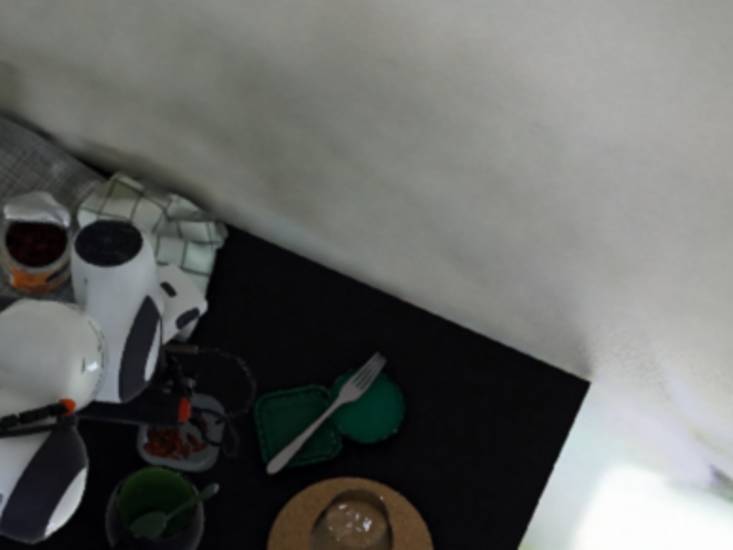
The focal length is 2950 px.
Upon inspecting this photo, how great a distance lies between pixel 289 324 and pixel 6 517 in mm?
848

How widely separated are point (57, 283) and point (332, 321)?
31.5 cm

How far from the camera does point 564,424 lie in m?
3.336

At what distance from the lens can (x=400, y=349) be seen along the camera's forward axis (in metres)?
3.356

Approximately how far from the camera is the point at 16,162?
3407mm

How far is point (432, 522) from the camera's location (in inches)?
128.93

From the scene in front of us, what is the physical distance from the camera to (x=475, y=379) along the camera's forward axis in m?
3.349

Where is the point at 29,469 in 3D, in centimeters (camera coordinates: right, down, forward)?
(-29.1, 16.8, 254.5)

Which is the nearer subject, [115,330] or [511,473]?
[115,330]

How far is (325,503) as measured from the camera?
3262mm

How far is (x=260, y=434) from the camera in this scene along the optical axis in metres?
3.298

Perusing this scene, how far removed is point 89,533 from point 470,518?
421mm

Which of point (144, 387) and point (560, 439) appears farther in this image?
point (560, 439)

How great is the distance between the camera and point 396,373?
3.344 meters

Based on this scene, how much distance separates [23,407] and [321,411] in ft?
2.523

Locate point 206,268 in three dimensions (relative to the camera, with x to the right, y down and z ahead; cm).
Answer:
(-18.1, -0.7, 334.6)
